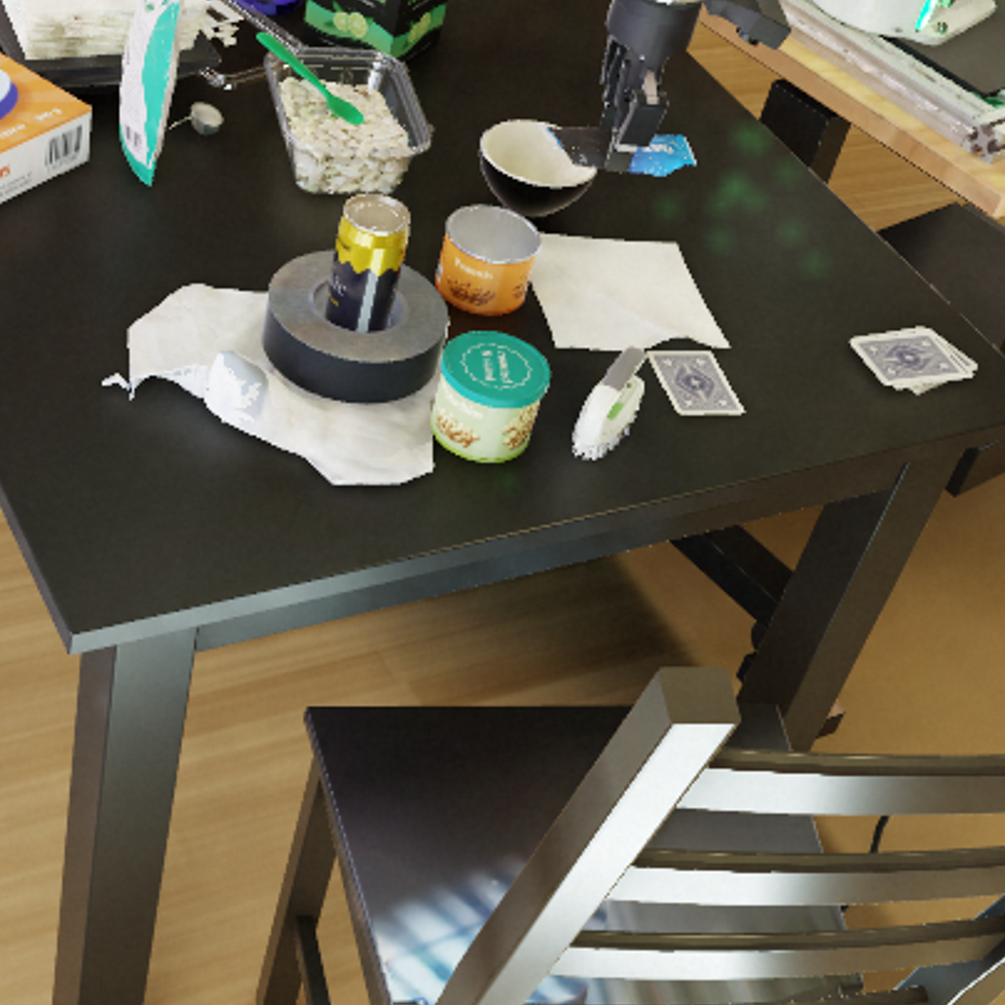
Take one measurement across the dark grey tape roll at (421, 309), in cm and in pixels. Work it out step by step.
Physical size ≈ 15.3 cm
Opposite edges: (263, 313), (442, 345)
Apparent size = √((442 − 263)² + (345 − 313)²) = 182 px
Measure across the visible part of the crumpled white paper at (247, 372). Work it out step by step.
Physical size ≈ 26.9 cm
Opposite edges: (129, 336), (432, 430)
Apparent size = √((432 − 129)² + (430 − 336)²) = 317 px
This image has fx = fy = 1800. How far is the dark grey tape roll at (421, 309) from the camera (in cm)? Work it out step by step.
Distance = focal length × physical size / apparent size = 1800 × 15.3 / 182 = 151.3 cm
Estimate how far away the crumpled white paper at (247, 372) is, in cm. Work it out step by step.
Distance = focal length × physical size / apparent size = 1800 × 26.9 / 317 = 152.7 cm
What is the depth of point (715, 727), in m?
0.90
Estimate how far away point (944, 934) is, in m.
1.21
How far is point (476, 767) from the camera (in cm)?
160.3
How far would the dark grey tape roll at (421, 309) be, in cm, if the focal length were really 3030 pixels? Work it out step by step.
Distance = focal length × physical size / apparent size = 3030 × 15.3 / 182 = 254.7 cm
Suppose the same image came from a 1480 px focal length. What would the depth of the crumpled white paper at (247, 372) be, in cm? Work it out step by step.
Distance = focal length × physical size / apparent size = 1480 × 26.9 / 317 = 125.6 cm
